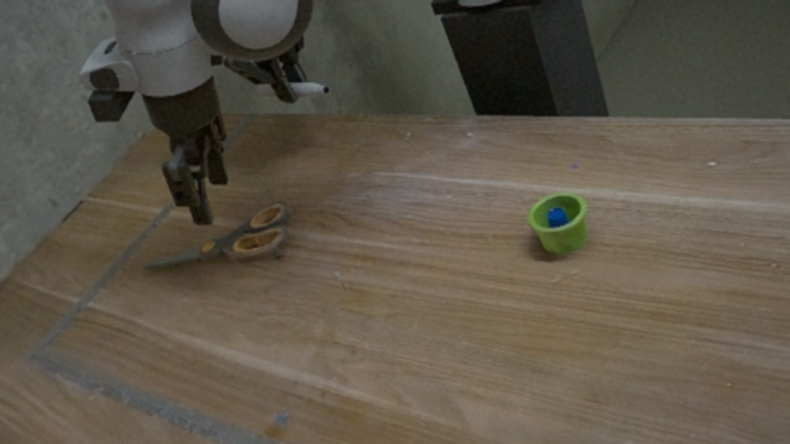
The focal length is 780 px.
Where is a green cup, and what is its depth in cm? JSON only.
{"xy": [575, 235], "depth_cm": 68.7}
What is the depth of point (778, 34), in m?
2.133
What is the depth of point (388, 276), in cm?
78.8
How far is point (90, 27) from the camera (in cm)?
120.6
